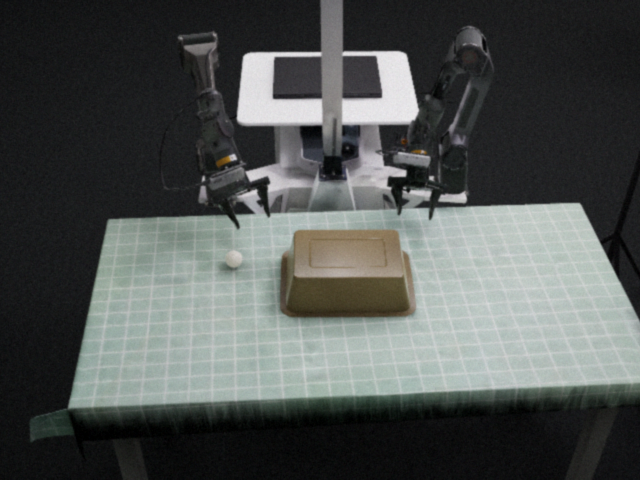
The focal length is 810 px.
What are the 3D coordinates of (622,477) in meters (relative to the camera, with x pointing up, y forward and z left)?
(-0.683, 2.343, -0.870)

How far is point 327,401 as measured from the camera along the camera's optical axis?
1.65 m

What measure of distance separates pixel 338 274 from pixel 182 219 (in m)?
0.51

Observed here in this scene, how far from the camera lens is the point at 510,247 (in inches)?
78.70

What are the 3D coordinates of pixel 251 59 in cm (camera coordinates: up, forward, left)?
(56.8, 256.1, 21.6)

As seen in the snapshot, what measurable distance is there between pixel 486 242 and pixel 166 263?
2.571 ft

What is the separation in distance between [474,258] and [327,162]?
467mm

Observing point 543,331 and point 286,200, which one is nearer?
point 543,331

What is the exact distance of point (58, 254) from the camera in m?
3.08

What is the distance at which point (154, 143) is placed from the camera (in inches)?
143.77

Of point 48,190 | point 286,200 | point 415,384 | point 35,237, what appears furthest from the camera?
point 48,190

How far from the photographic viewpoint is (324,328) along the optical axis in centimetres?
178.9

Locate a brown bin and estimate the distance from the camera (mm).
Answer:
[334,275], 1785 mm

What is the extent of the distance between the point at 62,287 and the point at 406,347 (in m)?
1.63

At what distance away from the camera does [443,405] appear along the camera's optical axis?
1683 mm

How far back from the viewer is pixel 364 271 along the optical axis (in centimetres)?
179.5

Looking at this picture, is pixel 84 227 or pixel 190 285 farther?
pixel 84 227

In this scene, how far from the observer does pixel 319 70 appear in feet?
8.10
